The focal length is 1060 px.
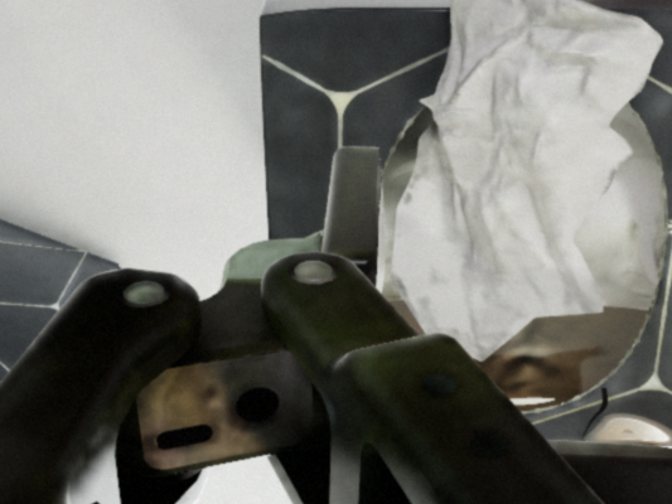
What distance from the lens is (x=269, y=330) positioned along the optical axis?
0.391ft

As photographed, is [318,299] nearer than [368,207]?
Yes

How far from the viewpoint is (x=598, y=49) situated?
191 millimetres

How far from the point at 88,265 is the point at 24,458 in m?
0.304

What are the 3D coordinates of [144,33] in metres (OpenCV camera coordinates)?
(-0.064, -0.073, 0.356)

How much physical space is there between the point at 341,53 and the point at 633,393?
0.361ft

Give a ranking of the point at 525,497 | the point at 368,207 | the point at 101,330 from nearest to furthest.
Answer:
the point at 525,497
the point at 101,330
the point at 368,207

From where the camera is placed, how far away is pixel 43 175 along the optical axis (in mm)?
382

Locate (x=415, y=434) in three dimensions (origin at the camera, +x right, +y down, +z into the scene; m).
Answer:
(0.007, 0.015, 0.088)

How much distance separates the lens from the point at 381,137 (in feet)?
0.748

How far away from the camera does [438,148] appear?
23.5 cm

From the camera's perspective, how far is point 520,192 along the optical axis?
227mm

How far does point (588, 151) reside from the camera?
0.687ft

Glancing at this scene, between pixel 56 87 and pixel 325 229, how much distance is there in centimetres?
25.5

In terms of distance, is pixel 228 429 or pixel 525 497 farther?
pixel 228 429

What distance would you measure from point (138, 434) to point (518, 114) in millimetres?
116

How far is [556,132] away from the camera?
0.205 meters
